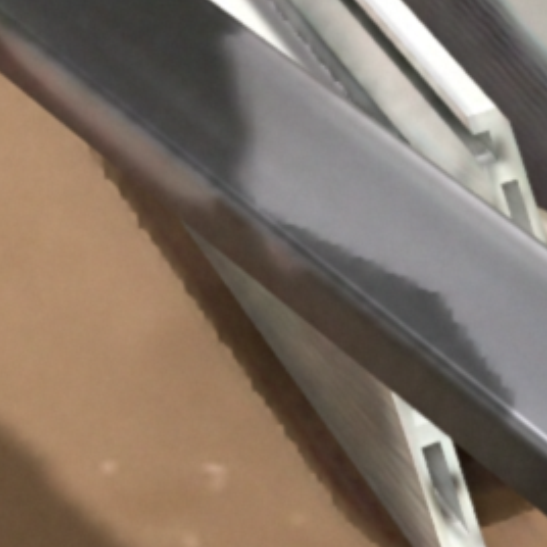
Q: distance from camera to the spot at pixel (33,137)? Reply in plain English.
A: That's 47.5cm.
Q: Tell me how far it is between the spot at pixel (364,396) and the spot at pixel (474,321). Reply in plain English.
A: 11.0cm or so.
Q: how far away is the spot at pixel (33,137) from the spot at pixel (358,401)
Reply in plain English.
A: They're about 10.0cm apart.
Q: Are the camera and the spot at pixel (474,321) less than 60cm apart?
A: Yes.
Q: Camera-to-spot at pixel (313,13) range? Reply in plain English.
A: The spot at pixel (313,13) sits about 44.7cm away.
